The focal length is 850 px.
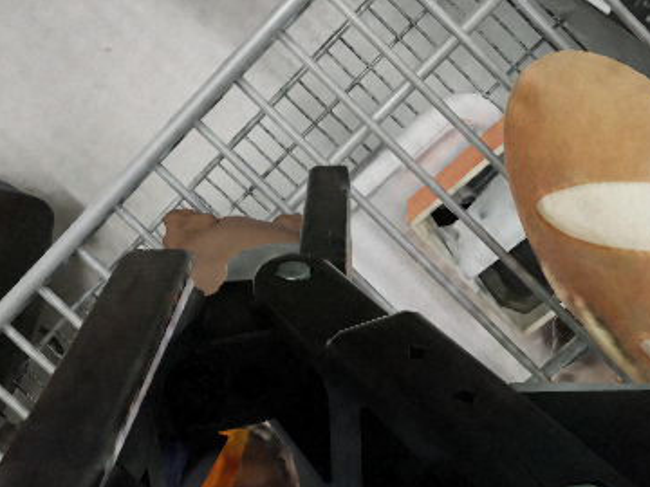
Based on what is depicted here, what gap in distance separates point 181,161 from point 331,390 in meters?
0.937

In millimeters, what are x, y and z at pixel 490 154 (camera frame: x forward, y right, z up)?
(273, 53, 29)

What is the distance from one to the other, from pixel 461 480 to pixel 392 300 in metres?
0.637

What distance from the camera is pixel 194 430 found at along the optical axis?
0.395 ft

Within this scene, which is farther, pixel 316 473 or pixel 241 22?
pixel 241 22

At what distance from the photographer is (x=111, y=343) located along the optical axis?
9.9cm

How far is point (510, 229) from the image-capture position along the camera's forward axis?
636 millimetres

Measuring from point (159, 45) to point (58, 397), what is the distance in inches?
37.21

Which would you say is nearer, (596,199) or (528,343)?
(596,199)

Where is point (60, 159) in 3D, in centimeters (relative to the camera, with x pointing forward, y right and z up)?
(102.6, -32.1, 10.2)

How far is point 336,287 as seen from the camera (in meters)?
0.116

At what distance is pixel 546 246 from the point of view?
24.0 cm

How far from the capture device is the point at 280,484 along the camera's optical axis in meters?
0.278

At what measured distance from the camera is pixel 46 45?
995mm

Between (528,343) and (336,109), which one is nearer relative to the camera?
(528,343)

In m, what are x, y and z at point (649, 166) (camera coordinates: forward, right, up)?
(0.221, 0.085, 0.020)

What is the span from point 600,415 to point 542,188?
0.471ft

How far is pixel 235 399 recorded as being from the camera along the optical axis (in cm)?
12.0

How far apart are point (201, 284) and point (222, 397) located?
0.416 ft

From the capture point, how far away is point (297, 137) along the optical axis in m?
0.275

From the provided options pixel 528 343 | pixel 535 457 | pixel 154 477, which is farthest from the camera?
pixel 528 343

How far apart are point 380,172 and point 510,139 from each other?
0.442 m

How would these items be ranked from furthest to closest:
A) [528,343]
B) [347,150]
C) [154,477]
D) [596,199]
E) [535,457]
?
1. [528,343]
2. [347,150]
3. [596,199]
4. [154,477]
5. [535,457]
